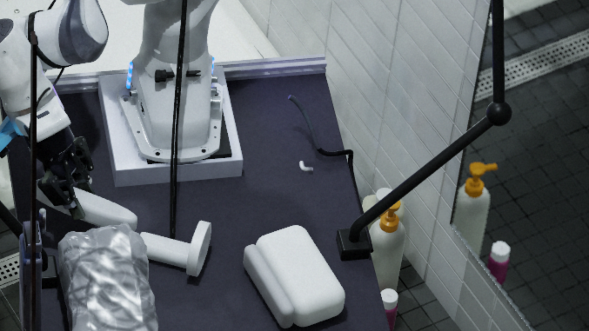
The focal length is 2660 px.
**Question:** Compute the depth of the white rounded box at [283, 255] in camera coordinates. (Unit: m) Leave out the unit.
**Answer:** 4.39

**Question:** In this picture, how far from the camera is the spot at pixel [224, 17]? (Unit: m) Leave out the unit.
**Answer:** 6.04

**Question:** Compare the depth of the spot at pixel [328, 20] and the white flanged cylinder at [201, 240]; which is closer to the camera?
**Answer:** white flanged cylinder at [201, 240]

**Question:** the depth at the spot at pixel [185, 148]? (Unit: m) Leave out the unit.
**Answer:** 4.53

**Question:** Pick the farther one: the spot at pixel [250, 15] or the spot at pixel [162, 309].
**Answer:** spot at pixel [250, 15]

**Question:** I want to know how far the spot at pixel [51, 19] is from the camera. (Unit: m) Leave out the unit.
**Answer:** 4.31

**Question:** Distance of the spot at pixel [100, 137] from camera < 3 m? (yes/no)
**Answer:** No.

